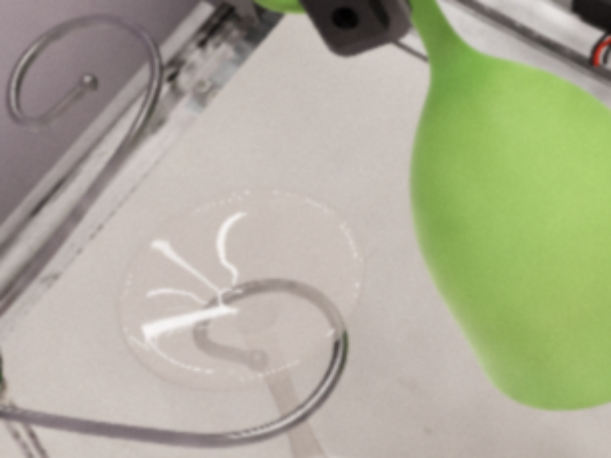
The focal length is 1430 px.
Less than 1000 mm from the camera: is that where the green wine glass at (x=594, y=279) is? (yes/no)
yes
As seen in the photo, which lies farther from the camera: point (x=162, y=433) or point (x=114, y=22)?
point (x=114, y=22)
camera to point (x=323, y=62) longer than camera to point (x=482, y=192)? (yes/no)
yes
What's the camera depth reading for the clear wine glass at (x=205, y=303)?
392 mm
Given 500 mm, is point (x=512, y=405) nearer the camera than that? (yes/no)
no
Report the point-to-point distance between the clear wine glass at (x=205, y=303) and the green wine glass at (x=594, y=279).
113 mm
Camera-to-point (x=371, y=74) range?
829 mm
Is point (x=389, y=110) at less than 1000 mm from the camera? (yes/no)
yes
